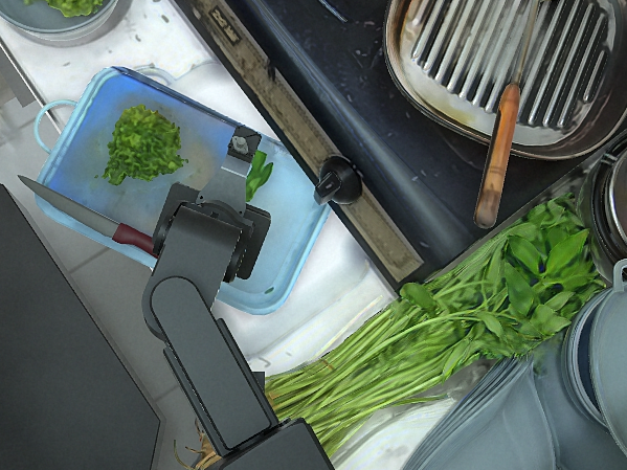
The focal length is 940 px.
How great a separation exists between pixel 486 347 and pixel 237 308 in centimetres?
27.0

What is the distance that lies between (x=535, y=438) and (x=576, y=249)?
0.670 ft

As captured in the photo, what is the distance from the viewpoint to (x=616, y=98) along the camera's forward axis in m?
0.964

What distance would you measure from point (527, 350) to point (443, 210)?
0.179 meters

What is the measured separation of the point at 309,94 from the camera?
0.987 m

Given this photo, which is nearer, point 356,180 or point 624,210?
point 356,180

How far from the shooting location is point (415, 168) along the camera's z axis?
3.195ft

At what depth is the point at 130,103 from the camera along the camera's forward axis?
104.5 cm

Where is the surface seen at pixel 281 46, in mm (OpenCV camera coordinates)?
(-34, -198, 988)

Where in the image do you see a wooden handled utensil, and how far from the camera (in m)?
(508, 121), 0.905 m

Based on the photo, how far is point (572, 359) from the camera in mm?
967

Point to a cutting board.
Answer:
(126,204)

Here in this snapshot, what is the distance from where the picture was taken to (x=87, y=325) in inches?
61.92

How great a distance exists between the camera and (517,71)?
0.929m

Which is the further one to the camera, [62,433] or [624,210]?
[62,433]

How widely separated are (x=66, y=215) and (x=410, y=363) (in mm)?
407

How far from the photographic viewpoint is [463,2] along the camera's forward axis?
983 millimetres

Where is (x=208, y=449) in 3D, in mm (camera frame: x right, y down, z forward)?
(-110, 226, 991)

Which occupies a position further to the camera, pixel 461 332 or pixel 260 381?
pixel 461 332
